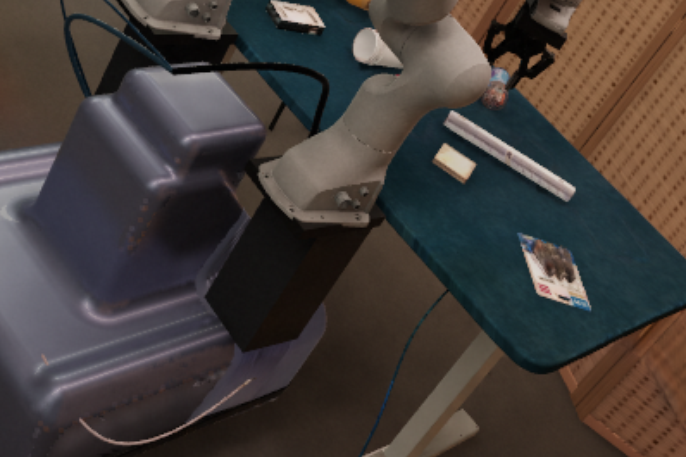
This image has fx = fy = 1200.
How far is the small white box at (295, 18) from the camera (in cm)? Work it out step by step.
Real size: about 12.0 cm
Endpoints: (267, 13), (322, 23)
Size in the image = sqrt((322 - 267)^2 + (23 - 13)^2) = 56 px
Distance = focal length * real size / size in the image = 1200 * 12.0 / 56 = 257.1 cm
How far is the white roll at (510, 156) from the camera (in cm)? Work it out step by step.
Real size: about 30.6 cm
Endpoints: (447, 117), (571, 194)
Size in the image = sqrt((571 - 447)^2 + (194 - 117)^2) = 146 px
Distance = focal length * real size / size in the image = 1200 * 30.6 / 146 = 251.5 cm
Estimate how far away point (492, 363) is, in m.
2.555
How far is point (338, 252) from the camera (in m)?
2.140
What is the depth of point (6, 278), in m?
2.098
